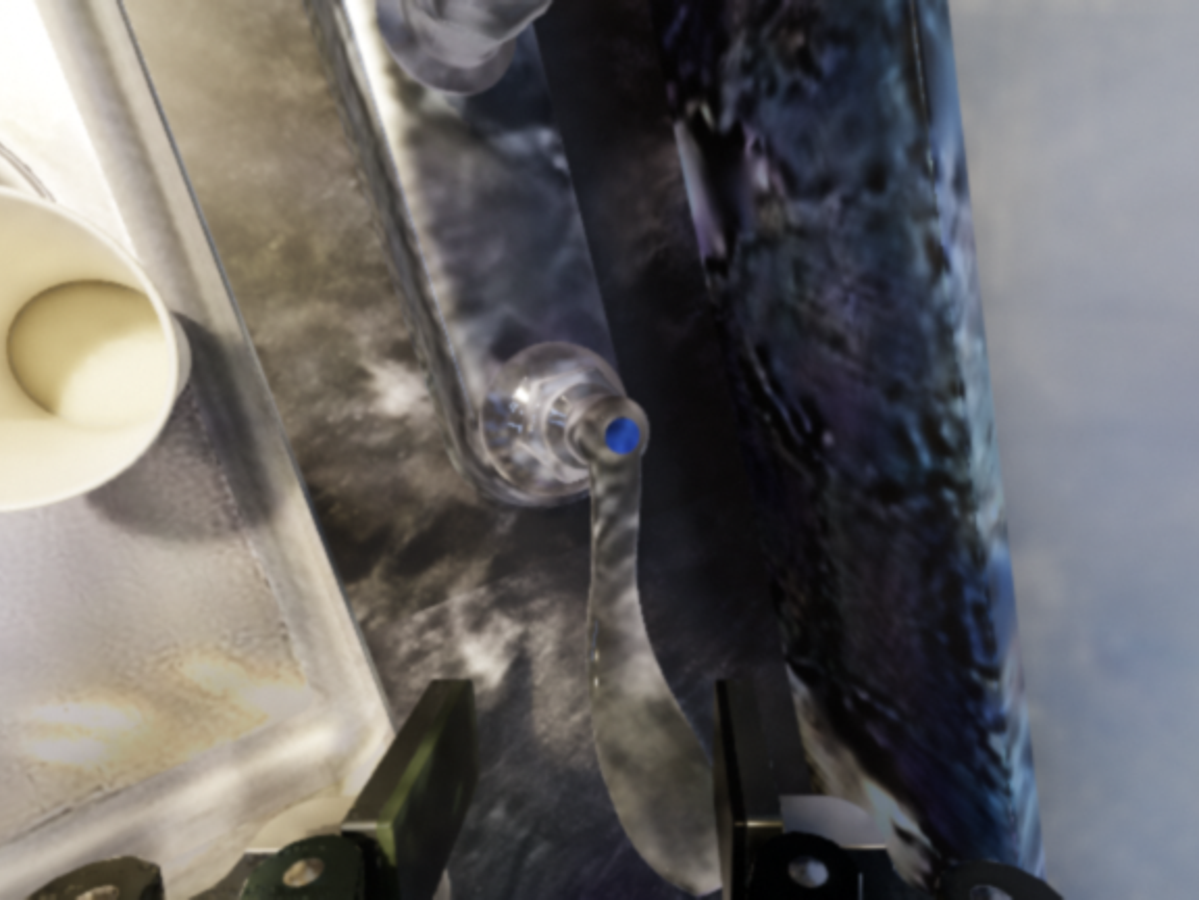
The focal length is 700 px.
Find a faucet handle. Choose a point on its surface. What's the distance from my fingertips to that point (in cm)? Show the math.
Where the fingertips would meet: pixel (595, 720), depth ~ 12.5 cm
Faucet handle: pixel (640, 784), depth ~ 15.0 cm
Ahead = object depth - fingertip depth = 15.0 - 12.5 = 2.5 cm
Right of the fingertips ~ 0.7 cm
Down from the fingertips ~ 2.3 cm
Total distance = sqrt(ahead**2 + right**2 + down**2) = sqrt(2.5**2 + 0.7**2 + 2.3**2) = 3.5 cm
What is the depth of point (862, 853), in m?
0.085
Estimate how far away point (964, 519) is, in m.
0.169
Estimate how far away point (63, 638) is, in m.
0.287
